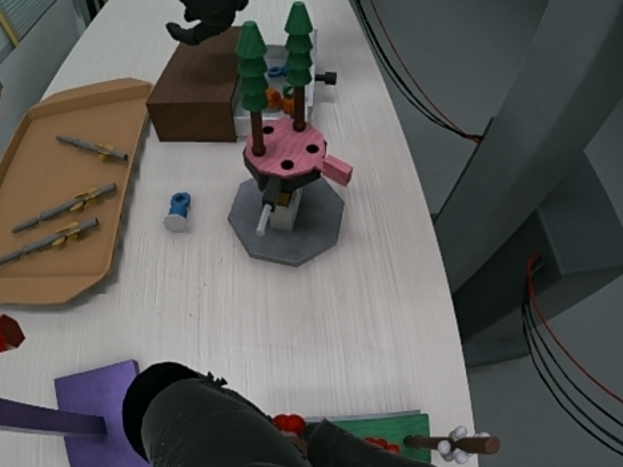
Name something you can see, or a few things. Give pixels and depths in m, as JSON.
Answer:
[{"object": "dead stem", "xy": [117, 155], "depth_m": 0.466}, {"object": "fir stem", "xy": [252, 100], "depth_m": 0.273}, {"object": "purple stand", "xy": [107, 387], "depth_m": 0.317}, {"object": "black pink octagonal hub", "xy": [285, 166], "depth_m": 0.340}]

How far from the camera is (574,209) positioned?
0.607m

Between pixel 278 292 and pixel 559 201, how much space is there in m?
0.596

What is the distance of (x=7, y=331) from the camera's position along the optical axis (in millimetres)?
82

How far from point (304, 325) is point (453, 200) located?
1.670 feet

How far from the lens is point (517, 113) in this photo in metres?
0.485

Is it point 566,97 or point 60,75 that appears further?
point 60,75

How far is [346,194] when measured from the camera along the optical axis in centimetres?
47.5

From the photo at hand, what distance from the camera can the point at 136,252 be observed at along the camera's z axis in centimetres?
41.7

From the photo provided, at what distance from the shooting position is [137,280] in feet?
1.306

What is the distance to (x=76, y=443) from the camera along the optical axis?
28.1 centimetres

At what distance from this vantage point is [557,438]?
36.71 inches

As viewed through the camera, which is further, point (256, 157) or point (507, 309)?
point (507, 309)

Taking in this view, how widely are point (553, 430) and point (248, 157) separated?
134.6 cm

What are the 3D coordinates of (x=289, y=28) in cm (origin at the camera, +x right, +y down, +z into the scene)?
(-1.6, -16.2, 25.4)

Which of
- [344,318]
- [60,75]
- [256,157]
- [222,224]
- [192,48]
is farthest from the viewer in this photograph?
[60,75]

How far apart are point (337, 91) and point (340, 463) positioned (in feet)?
1.940

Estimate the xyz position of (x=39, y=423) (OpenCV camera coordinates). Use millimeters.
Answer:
(-205, 145, 192)
